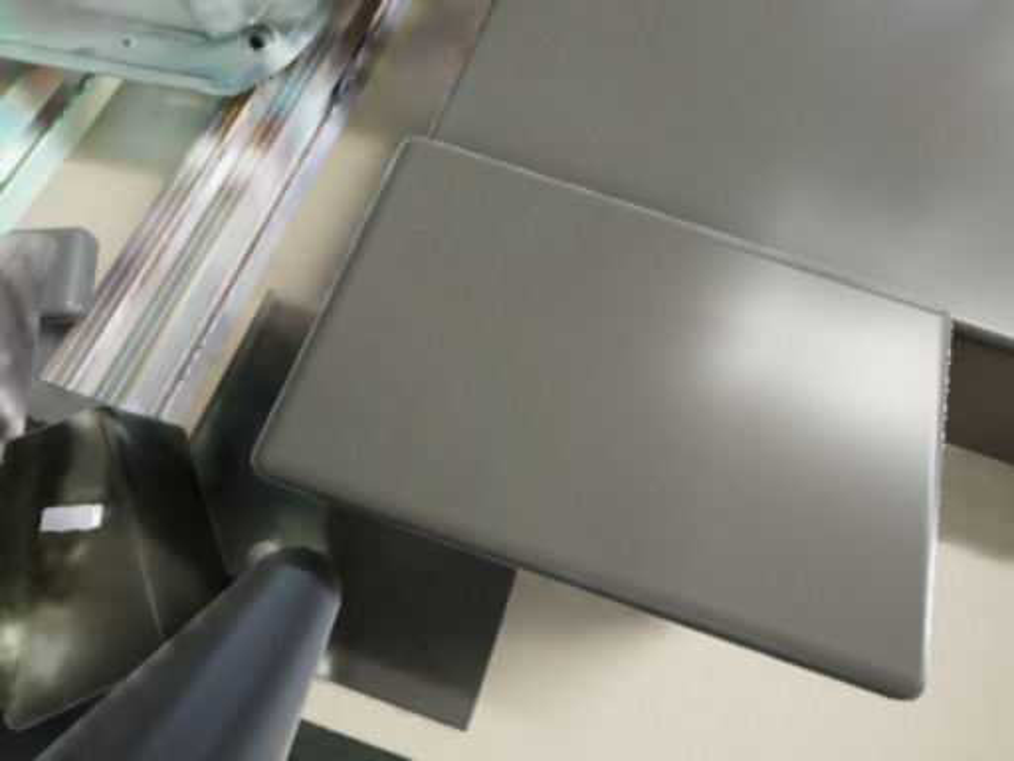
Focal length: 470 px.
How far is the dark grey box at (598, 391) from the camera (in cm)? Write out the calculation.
Physical size: about 17.1 cm
Endpoints: (327, 296), (938, 510)
Apparent size = sqrt((938 - 327)^2 + (510 - 296)^2) = 647 px
Distance from the camera = focal length * physical size / apparent size = 470 * 17.1 / 647 = 12.4 cm
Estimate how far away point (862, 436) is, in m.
0.12
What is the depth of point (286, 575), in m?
0.14
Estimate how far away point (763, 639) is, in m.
0.11
